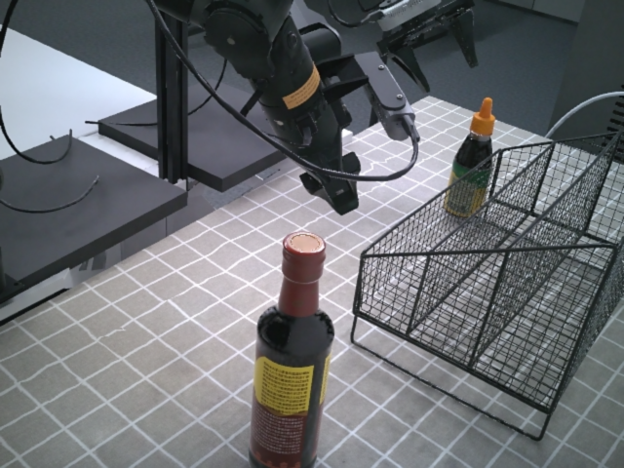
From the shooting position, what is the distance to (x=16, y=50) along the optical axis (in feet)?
4.651

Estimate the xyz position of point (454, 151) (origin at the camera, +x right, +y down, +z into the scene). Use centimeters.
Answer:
(24.3, -14.0, 125.9)

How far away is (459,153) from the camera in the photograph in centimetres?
102.9

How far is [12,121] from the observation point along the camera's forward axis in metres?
1.168

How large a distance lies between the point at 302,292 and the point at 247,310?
314mm

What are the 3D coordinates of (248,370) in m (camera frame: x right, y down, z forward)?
(-0.067, 0.143, 0.776)

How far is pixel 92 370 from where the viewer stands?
756mm

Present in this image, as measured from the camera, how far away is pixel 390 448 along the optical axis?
708 mm

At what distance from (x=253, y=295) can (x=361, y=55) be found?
337 mm

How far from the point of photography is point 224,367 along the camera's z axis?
77.7 cm

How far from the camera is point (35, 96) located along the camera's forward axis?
1.254m

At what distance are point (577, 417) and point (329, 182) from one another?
14.63 inches

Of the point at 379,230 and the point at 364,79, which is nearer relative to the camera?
the point at 364,79

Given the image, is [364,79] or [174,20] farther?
[174,20]

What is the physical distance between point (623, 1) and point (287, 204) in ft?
2.374

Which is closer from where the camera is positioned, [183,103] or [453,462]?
[453,462]

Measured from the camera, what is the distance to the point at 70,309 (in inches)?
32.72
